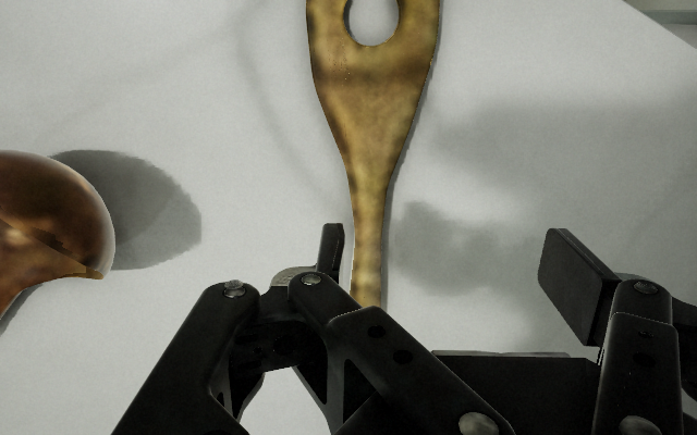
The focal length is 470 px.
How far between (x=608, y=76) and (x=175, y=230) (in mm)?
233

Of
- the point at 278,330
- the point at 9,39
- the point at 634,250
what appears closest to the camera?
the point at 278,330

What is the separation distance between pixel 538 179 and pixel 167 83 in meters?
0.19

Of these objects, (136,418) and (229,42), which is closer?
(136,418)

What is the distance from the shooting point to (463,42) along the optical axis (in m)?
0.22

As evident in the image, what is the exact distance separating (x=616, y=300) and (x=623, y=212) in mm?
168

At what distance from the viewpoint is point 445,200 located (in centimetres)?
25.1

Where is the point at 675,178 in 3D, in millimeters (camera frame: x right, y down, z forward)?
(173, -20, 249)

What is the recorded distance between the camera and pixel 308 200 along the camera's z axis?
0.816 ft

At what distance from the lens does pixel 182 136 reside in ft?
0.77

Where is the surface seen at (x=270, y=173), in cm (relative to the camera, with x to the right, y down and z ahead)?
(-4.0, -2.3, 24.2)

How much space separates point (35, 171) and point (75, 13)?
81 millimetres

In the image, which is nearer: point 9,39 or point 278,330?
point 278,330

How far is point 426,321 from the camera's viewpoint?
0.28 meters

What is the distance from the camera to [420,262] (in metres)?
0.27

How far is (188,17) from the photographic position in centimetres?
21.2

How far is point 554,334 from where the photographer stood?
287 mm
